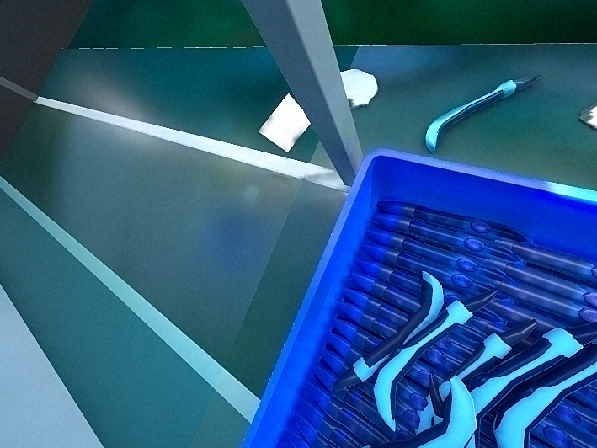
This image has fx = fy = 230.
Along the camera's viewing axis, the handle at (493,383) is 23.5 centimeters out.
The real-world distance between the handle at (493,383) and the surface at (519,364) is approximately 3.2 centimeters.
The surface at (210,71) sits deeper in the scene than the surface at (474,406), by 49.3 centimeters.
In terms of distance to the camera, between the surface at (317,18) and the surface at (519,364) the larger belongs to the surface at (519,364).
